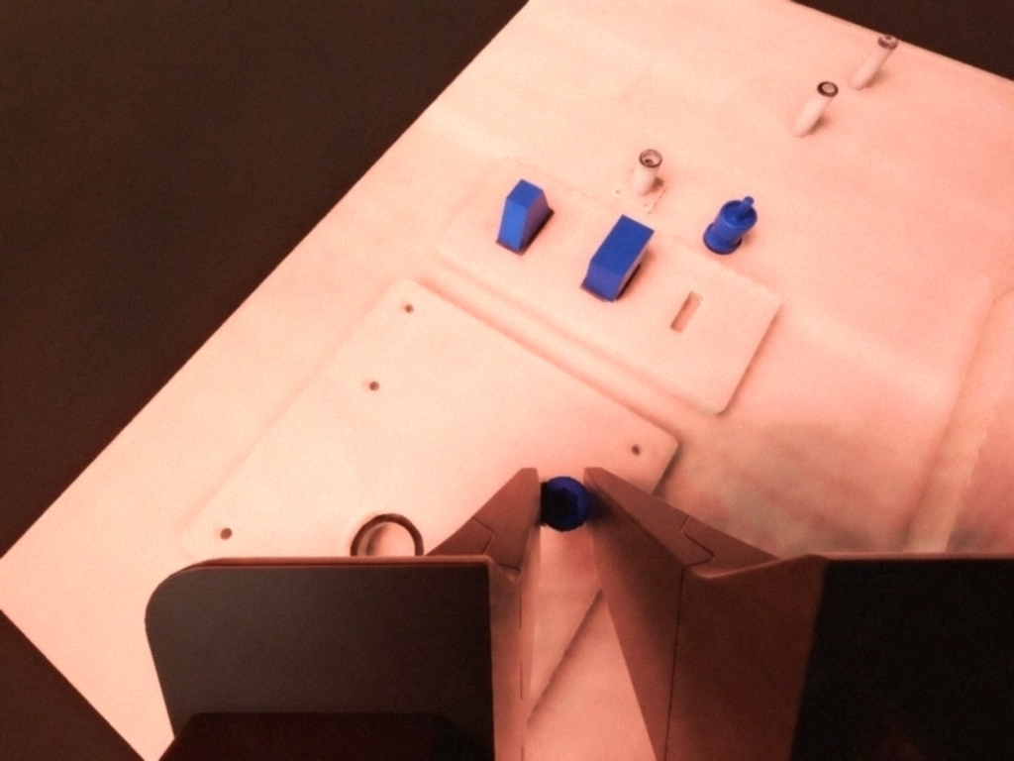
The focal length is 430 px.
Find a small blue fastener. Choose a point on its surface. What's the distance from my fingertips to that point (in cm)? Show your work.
Where the fingertips would meet: at (555, 489), depth ≈ 10.9 cm
Small blue fastener: at (572, 513), depth ≈ 10.3 cm
Ahead = object depth − fingertip depth = 10.3 − 10.9 = -0.6 cm
Right of the fingertips ≈ 0.4 cm
Down from the fingertips ≈ 0.5 cm
Straight-line distance = √(ahead² + right² + down²) = √((-0.6)² + 0.4² + 0.5²) = 0.9 cm
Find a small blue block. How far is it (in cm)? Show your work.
Location: (531, 204)
Opposite edges: (500, 241), (540, 188)
Span in the image = √((540 − 500)² + (241 − 188)²) = 66 px
Physical span ≈ 2.3 cm
Depth = focal length × physical span ÷ span in the image = 430 × 2.3 ÷ 66 = 15.0 cm
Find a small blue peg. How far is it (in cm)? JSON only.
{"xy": [733, 218], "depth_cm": 15.4}
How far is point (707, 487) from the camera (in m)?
0.138
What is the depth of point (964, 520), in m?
0.120
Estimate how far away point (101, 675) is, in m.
0.126
